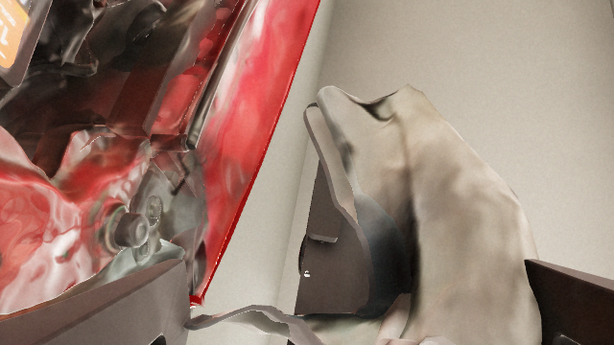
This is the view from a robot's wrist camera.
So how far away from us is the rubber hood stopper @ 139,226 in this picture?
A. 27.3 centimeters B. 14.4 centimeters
A
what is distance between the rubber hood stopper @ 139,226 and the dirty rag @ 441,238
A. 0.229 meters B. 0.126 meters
A
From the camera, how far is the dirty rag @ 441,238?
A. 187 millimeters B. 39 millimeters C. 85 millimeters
C
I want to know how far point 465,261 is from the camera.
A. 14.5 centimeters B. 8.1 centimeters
B
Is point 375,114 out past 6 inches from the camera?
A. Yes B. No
B
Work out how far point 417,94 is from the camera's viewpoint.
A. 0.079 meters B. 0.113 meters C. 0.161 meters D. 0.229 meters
B
